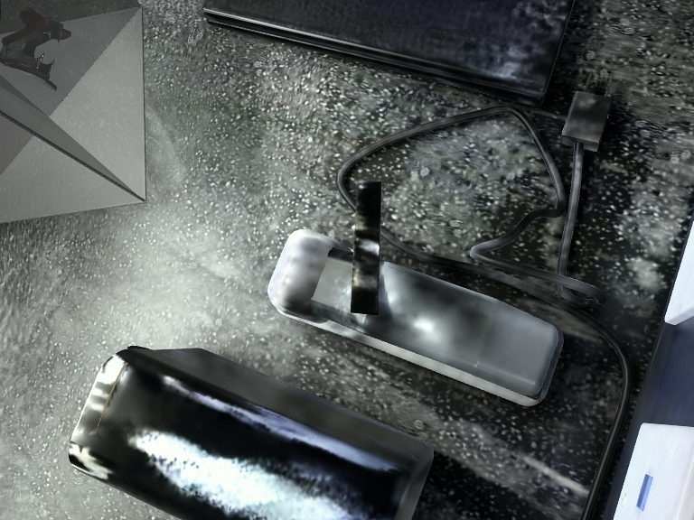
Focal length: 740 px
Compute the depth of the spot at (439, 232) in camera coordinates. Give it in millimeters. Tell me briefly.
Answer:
Looks like 458 mm.
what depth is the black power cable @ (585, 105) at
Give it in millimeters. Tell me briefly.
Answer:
435 mm from the camera.
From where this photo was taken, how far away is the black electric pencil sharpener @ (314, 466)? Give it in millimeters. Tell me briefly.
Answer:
Roughly 346 mm.
